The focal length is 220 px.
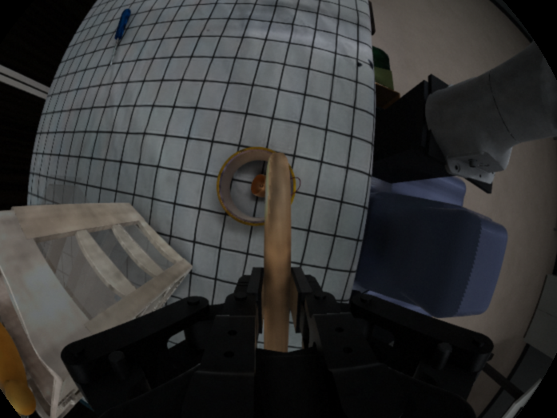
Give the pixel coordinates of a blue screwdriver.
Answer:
(120, 32)

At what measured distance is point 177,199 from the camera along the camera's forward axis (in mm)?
290

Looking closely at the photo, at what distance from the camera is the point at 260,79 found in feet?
0.943

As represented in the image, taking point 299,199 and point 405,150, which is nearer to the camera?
point 299,199

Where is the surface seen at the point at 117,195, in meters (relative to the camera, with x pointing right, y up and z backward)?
(-0.258, 0.024, -0.285)

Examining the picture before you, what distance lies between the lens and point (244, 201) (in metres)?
0.294

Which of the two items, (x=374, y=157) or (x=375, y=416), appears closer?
(x=375, y=416)

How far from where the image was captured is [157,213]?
0.950 ft

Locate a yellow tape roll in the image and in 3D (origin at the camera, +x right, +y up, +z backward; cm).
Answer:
[224, 192], at (-6.3, 2.0, -25.1)

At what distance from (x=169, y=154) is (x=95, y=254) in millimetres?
181

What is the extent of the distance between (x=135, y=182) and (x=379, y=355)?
13.93 inches

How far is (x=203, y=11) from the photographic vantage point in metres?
0.277

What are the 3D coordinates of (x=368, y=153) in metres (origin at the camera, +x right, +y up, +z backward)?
(0.133, 0.082, -0.297)

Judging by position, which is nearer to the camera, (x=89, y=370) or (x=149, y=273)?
(x=89, y=370)

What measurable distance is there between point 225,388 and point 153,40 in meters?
0.478

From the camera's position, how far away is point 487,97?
167 millimetres

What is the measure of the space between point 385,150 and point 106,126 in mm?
554

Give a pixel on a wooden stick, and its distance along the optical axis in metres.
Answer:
(272, 304), 0.112 metres

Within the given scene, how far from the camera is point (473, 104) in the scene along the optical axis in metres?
0.195

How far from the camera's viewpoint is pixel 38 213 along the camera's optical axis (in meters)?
0.114
